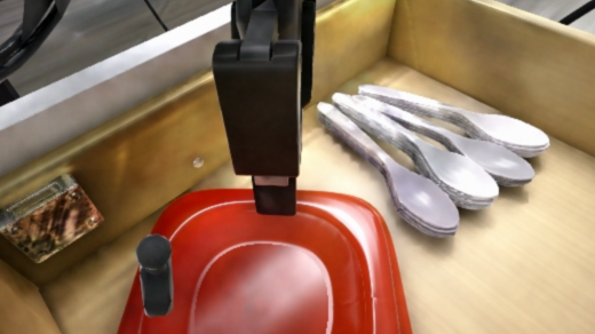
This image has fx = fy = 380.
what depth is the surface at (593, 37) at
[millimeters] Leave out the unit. 264
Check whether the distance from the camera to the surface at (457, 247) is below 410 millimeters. yes
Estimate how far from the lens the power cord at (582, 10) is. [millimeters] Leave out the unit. 350
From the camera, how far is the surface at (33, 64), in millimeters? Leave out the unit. 1625
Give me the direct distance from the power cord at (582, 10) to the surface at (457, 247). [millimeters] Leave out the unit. 265
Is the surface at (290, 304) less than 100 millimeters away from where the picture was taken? no
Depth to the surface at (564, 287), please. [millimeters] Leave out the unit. 232
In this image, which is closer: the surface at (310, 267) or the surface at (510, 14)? surface at (310, 267)
